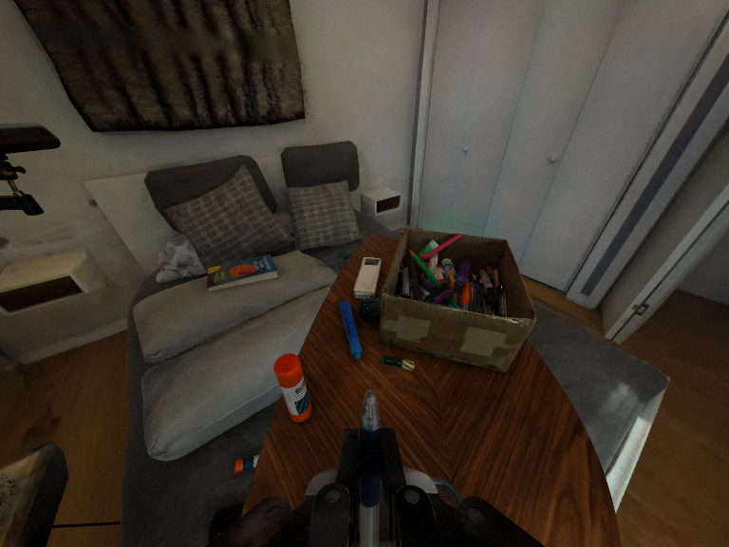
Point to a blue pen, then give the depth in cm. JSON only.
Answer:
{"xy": [368, 459], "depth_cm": 11.8}

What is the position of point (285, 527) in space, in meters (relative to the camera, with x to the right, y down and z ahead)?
(-0.024, 0.076, 0.073)

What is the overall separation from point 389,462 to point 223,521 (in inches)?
28.41

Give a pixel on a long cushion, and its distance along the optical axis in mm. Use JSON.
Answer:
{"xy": [181, 332], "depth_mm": 718}

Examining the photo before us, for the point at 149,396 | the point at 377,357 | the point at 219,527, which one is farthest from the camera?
the point at 149,396

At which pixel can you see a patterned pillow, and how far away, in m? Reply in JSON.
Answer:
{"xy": [237, 216], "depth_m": 1.378}

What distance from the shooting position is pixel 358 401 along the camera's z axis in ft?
1.080

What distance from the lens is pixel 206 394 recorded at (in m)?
0.636

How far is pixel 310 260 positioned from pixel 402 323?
2.667 feet

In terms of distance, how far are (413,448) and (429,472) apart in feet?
0.086

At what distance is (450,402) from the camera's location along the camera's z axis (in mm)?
328

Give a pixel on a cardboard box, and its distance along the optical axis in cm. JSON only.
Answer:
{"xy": [469, 344], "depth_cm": 34.6}

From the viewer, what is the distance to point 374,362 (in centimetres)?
37.8

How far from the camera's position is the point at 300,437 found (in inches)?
11.58

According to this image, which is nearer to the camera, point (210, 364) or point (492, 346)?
point (492, 346)

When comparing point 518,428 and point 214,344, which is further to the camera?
point 214,344

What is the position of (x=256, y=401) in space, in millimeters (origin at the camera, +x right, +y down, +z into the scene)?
(-309, 366, 697)

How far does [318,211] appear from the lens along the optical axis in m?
1.608

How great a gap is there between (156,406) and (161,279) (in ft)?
3.266

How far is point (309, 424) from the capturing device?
0.306 meters

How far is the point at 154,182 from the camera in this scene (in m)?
1.408
